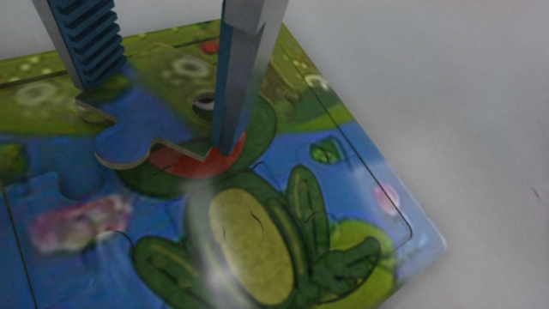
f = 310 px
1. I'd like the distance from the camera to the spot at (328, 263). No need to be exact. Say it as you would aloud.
Eleven centimetres.
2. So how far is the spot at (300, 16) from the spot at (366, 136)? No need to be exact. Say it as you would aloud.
Nine centimetres.
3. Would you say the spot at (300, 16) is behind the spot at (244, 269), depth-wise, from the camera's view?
Yep.
